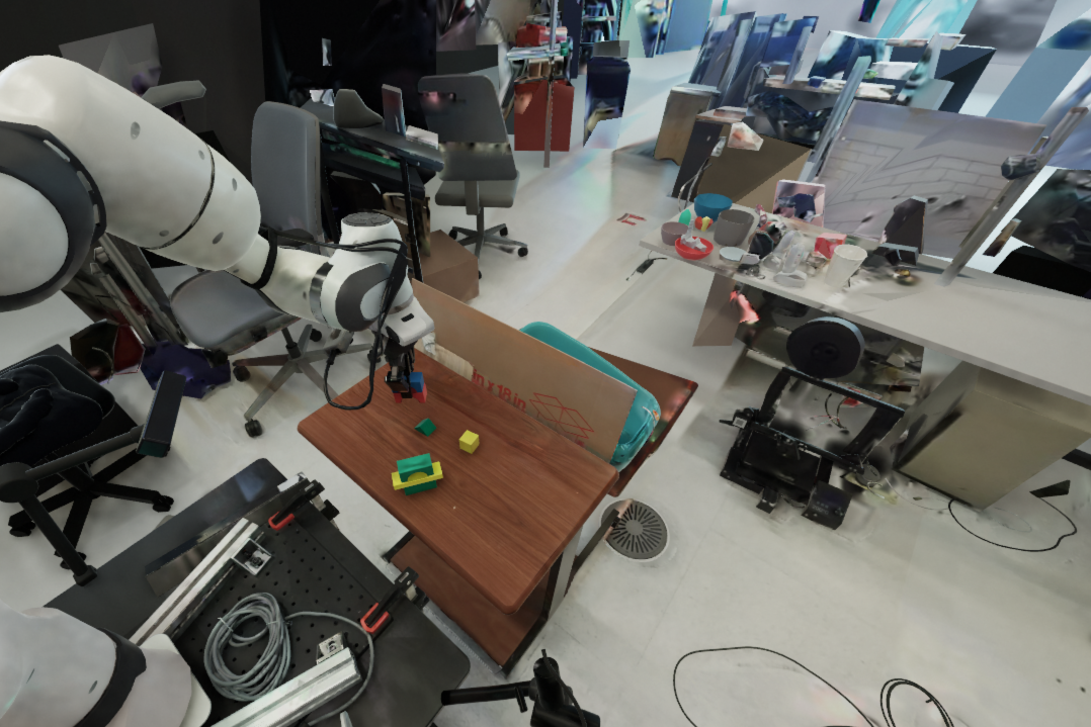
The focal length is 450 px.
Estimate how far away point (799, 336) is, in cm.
130.8
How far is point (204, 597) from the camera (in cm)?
71.7
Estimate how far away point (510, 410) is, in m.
0.98
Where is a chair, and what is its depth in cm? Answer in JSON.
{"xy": [475, 130], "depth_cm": 219.8}
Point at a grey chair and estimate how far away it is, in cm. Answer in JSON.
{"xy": [212, 305], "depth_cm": 160.9}
